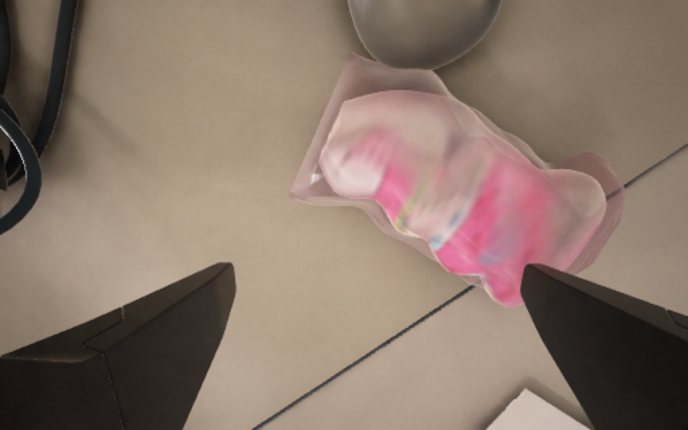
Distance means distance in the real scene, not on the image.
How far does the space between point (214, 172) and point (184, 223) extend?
32 mm

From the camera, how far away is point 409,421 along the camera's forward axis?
8.96 inches

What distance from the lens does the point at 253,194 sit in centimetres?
18.4

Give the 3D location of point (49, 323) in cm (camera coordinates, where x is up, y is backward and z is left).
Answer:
(-6.0, -20.0, 16.2)

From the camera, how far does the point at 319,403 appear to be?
0.726 feet

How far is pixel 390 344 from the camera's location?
0.212 meters

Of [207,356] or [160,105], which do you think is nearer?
[207,356]

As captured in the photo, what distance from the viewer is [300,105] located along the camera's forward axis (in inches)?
6.81

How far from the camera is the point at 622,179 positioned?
0.189 metres

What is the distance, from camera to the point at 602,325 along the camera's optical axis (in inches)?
3.06

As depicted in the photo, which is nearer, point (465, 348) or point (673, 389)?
point (673, 389)

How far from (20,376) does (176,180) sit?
148 millimetres

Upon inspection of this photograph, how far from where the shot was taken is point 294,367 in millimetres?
213

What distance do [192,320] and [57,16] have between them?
16.3 cm

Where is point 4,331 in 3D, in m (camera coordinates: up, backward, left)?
(-0.064, -0.200, 0.187)

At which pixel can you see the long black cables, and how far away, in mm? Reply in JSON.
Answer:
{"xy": [63, 22], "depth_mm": 155}

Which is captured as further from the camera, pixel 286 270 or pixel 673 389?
pixel 286 270

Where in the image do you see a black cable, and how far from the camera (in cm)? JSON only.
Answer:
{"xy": [20, 145], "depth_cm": 14.8}

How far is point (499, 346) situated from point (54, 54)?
26.9 centimetres
